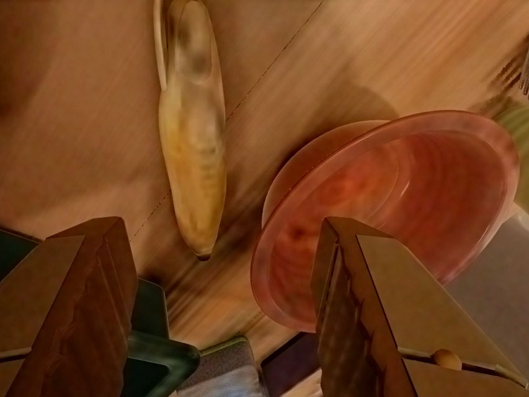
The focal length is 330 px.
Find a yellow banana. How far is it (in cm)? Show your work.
Location: (195, 103)
Edge pixels: (159, 131), (225, 128)
Size in pixels = sqrt((225 - 159)^2 + (131 - 128)^2) = 66 px
Actual size ≈ 3.4 cm
Distance from the camera = focal length * actual size / size in pixels = 330 * 3.4 / 66 = 17.0 cm
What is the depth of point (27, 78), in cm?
16.1
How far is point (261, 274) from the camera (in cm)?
17.9
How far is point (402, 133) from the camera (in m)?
0.148
